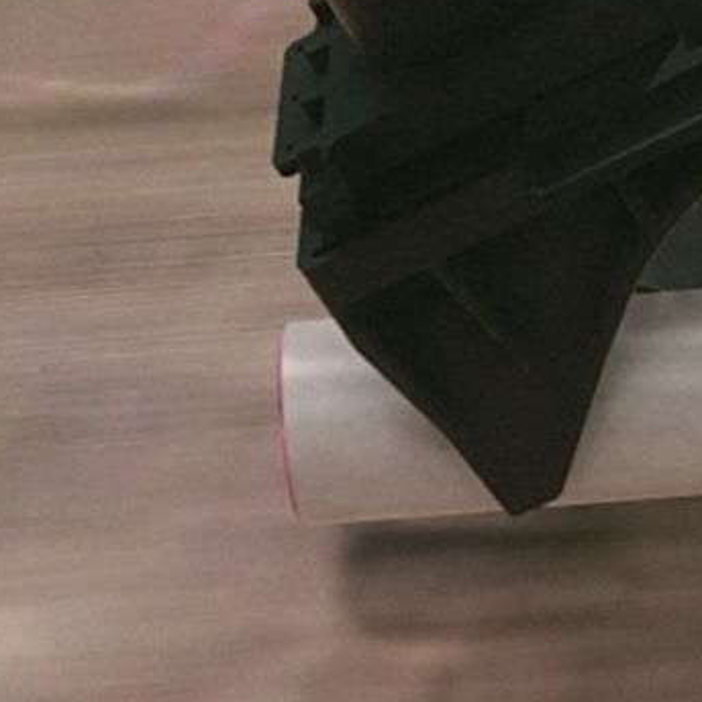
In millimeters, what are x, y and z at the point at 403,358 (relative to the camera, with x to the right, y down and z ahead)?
(10, 1, 702)

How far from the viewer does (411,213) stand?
67.1cm

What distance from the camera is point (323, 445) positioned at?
2.393 feet

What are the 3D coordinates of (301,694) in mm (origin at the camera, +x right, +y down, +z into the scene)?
(-10, 71, 730)

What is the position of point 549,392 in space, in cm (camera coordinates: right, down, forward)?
(4.0, 0.8, 71.2)

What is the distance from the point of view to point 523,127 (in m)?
0.67

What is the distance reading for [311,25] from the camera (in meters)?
1.01

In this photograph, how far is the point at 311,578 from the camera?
2.516 feet

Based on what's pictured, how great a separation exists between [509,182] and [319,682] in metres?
0.13

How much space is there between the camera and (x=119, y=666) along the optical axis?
743mm

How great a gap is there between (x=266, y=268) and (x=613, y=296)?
213mm

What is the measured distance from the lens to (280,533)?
78.3cm

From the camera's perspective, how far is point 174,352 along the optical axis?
855 millimetres

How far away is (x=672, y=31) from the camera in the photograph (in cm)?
68.0
